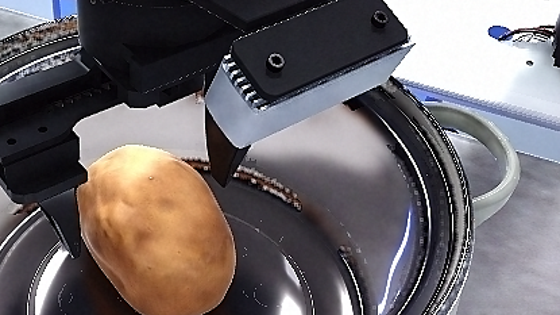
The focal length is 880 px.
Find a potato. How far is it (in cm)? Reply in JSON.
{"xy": [150, 198], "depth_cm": 38.4}
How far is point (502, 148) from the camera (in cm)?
39.2
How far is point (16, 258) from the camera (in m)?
0.431
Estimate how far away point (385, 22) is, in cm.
27.5
